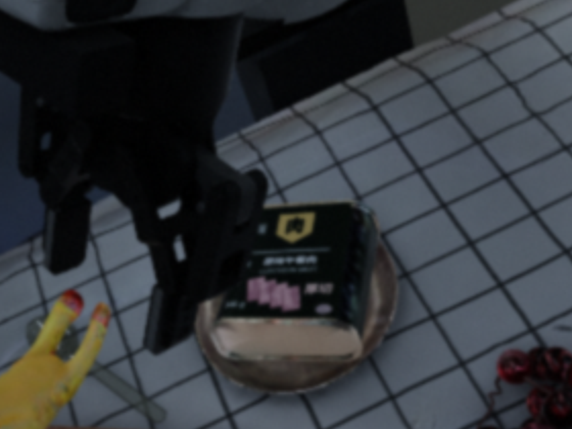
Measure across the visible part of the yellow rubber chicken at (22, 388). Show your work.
True span ~ 3.4 cm
Edges: (3, 373), (56, 415)
Span in the image = sqrt((56 - 3)**2 + (415 - 373)**2) = 68 px
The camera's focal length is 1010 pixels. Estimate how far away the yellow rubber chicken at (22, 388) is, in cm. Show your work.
Depth = focal length * true span / span in the image = 1010 * 3.4 / 68 = 50.5 cm
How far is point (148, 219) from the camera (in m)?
0.43
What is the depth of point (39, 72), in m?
0.36
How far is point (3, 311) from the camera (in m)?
0.74
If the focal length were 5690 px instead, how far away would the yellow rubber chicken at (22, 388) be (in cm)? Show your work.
Depth = focal length * true span / span in the image = 5690 * 3.4 / 68 = 284.5 cm
